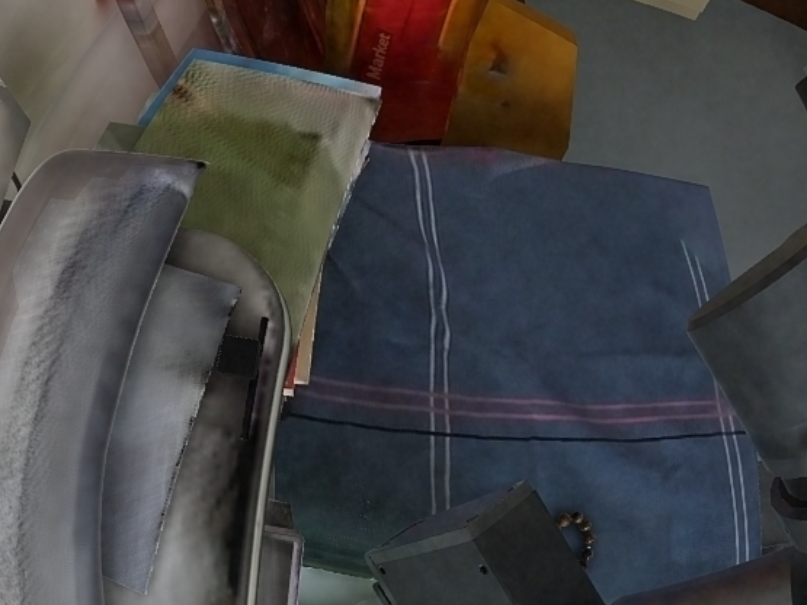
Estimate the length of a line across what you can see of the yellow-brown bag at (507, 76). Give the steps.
Physical span ≈ 17.4 cm
Endpoints: (461, 65), (572, 93)
Apparent span = √((572 − 461)² + (93 − 65)²) = 114 px
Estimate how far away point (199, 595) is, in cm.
14.7
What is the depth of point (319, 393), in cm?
41.6
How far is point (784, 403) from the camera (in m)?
0.094
